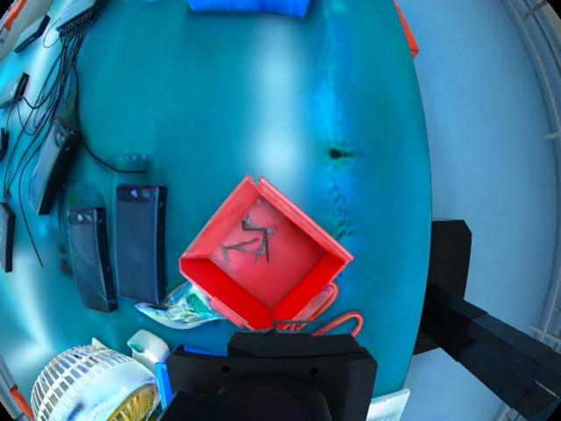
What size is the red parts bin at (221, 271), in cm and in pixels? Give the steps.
True size ~ 13.8 cm
Edge pixels: (211, 218), (317, 309)
Size in pixels = sqrt((317 - 211)**2 + (309 - 218)**2) = 140 px
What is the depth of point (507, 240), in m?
1.023
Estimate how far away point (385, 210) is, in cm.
27.6
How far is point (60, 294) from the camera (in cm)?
27.3
